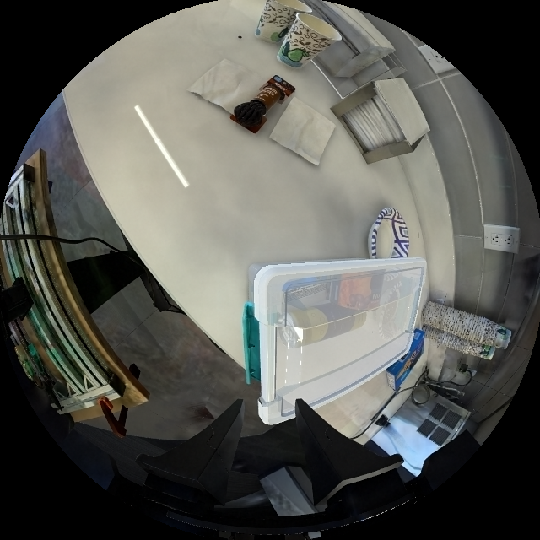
Moving straight along its axis, the tool tip reaches the level of the napkin at (397, 100) after 13.5 centimetres.
The camera sees the white paper napkin at (235, 82) at a depth of 19.1 centimetres.
Between the spot at pixel (210, 230) and the grey square napkin holder at (348, 100), my fingertips are closest to the spot at pixel (210, 230).
With respect to the fingers, the patterned bowl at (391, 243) is located on the right.
The along-axis distance from the fingertips to the patterned bowl works out to 28.7 centimetres.
